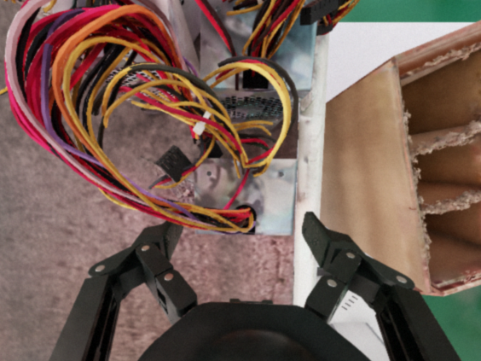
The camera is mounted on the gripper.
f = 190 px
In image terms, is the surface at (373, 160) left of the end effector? No
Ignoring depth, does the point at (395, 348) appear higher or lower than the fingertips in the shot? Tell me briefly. The point at (395, 348) is lower in the shot.
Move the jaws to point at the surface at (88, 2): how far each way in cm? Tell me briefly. The move is 9.8 cm left and 14.0 cm up.
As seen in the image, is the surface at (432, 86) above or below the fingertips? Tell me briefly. The surface at (432, 86) appears above the fingertips in the image.
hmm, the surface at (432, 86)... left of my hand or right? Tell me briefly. I'm going with right.
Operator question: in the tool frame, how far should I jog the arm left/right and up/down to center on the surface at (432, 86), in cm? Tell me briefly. Move the gripper 25.5 cm right and 10.6 cm up.
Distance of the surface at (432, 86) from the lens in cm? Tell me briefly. Looks like 25.7 cm.
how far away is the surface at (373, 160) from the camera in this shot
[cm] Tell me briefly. 24.3 cm or so.
